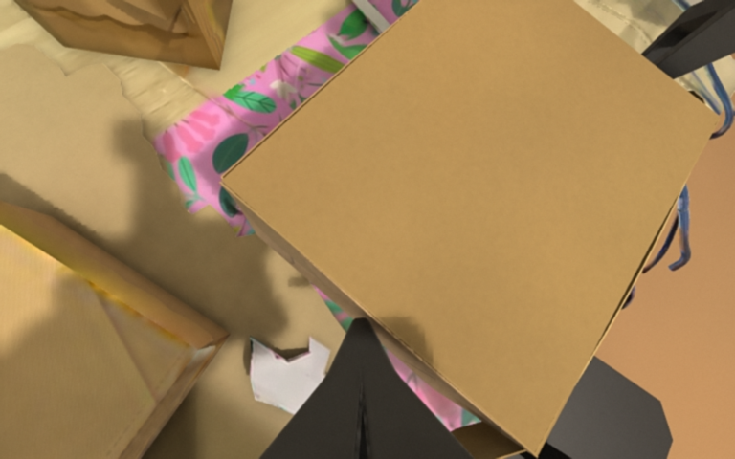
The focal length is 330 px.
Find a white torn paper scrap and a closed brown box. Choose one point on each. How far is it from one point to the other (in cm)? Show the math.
White torn paper scrap: pixel (298, 374), depth ≈ 21.1 cm
Closed brown box: pixel (434, 230), depth ≈ 9.7 cm
Gap across the image ≈ 11.1 cm
Depth gap = 21.1 − 9.7 = 11.4 cm
Straight-line distance = √(gap across the image² + depth gap²) = √(11.1² + 11.4²) = 15.9 cm
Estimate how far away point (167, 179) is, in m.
0.235
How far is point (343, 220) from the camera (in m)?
0.092
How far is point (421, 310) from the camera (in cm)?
9.1
